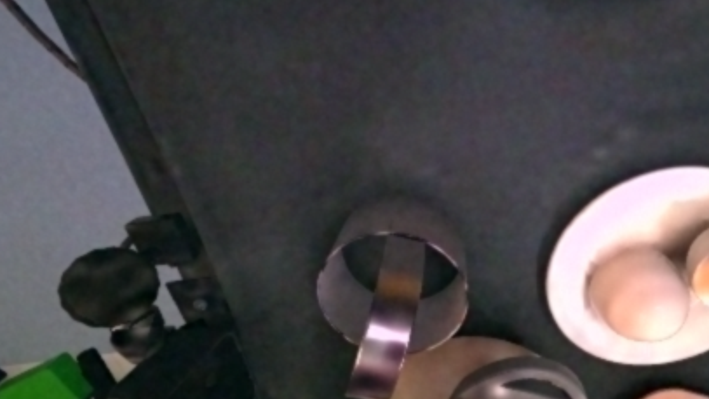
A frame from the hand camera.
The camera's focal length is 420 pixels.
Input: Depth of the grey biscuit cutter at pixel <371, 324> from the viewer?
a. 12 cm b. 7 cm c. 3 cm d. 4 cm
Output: a. 12 cm
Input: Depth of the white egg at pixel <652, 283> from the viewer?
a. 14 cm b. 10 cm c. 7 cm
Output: a. 14 cm
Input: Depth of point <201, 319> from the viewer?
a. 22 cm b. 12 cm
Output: a. 22 cm
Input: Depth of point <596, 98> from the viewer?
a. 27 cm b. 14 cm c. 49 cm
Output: b. 14 cm
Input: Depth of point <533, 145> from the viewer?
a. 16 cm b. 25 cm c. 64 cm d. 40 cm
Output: a. 16 cm
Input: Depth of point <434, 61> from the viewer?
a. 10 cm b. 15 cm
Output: b. 15 cm
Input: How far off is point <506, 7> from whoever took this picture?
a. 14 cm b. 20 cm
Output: a. 14 cm
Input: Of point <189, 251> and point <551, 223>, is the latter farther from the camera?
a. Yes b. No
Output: b. No
